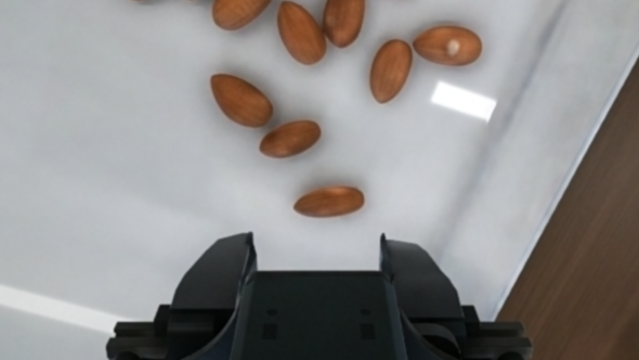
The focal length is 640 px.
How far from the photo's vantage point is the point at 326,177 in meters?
0.216

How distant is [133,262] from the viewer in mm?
229

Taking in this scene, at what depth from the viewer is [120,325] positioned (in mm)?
157

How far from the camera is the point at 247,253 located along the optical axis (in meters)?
0.177

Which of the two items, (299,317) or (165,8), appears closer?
(299,317)

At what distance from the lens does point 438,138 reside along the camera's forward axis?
0.690 ft

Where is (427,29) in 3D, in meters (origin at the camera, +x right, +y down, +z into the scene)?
(0.033, -0.045, 0.193)

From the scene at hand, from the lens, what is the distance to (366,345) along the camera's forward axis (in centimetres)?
10.4

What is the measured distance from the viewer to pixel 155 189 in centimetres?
21.7

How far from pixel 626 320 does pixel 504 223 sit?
83 mm

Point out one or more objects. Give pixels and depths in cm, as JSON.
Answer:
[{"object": "brown almond", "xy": [330, 204], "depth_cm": 21.2}]

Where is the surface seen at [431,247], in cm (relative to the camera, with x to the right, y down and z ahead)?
(4.0, 2.4, 22.7)

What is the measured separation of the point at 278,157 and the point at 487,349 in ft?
0.297

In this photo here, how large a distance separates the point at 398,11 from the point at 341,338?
11.9 cm

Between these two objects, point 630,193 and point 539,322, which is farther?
point 539,322

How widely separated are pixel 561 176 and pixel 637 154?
2.03 inches

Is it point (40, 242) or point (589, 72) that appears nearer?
point (589, 72)

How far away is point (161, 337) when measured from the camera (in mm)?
153
